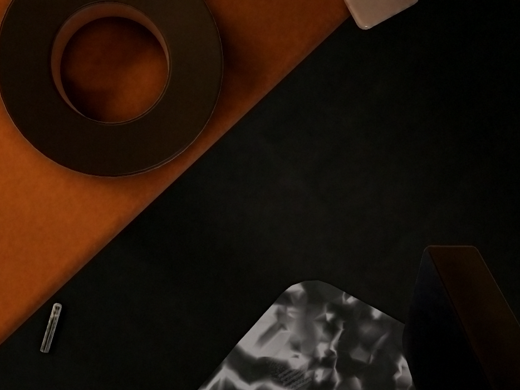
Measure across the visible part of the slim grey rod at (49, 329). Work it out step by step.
Physical size ≈ 6.1 cm
Endpoints: (43, 352), (58, 303)
Apparent size = √((58 - 43)² + (352 - 303)²) = 51 px
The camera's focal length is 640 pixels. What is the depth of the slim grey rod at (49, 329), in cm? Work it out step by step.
Depth = focal length × physical size / apparent size = 640 × 6.1 / 51 = 76.5 cm
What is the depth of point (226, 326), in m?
0.780
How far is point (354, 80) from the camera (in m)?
0.770
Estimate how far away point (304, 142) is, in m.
0.771
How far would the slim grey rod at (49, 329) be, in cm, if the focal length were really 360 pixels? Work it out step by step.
Depth = focal length × physical size / apparent size = 360 × 6.1 / 51 = 43.1 cm
